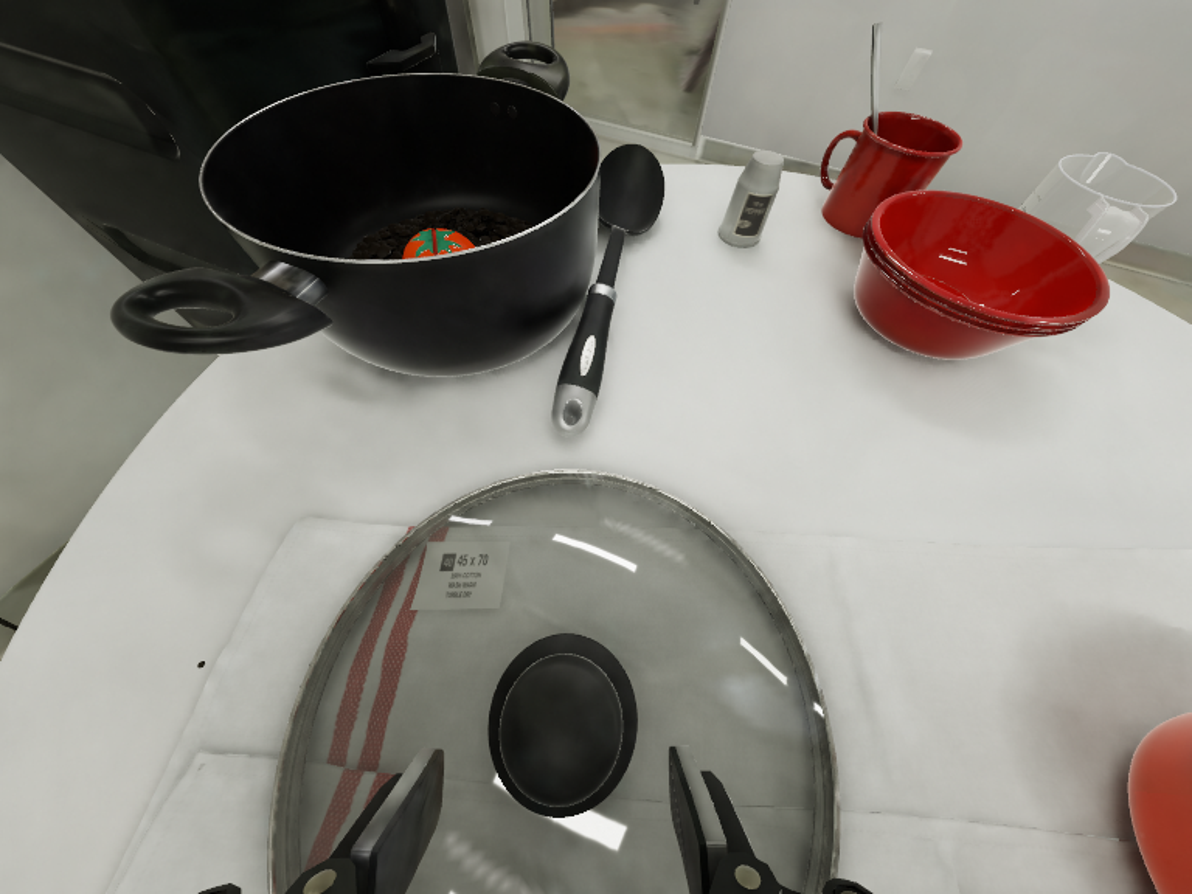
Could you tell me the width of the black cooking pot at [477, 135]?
about 292 mm
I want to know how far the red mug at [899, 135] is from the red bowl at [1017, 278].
about 193 mm
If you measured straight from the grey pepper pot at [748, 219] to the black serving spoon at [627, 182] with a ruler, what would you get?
about 136 mm
